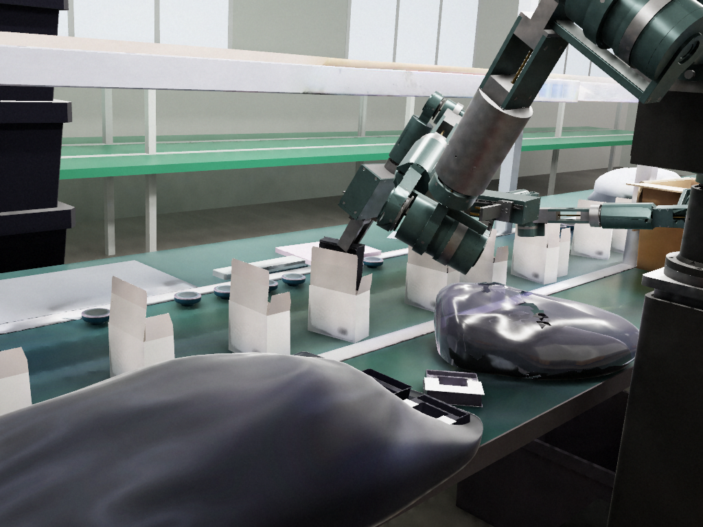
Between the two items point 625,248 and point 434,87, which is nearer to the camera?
point 434,87

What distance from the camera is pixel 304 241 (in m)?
2.111

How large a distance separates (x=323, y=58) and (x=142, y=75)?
1.056 feet

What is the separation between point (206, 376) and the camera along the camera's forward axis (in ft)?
2.613

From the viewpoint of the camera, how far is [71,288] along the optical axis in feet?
5.107

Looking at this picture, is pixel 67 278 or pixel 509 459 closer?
pixel 67 278

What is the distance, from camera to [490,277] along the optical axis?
163.5 centimetres

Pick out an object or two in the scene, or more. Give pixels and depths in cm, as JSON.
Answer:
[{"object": "white carton", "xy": [336, 280], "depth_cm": 134.6}]

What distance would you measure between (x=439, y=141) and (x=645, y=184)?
103.7 centimetres

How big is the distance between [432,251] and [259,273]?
0.363m

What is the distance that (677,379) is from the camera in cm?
104.9

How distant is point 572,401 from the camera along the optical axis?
1.174 m

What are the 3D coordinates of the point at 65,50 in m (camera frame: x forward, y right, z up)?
(0.887, -0.338, 0.252)

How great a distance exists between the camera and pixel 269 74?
1.104 meters

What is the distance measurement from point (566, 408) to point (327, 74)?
642 mm

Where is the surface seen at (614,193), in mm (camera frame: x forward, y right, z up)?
(2985, 1046, 280)

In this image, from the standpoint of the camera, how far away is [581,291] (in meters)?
1.779

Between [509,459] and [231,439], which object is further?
[509,459]
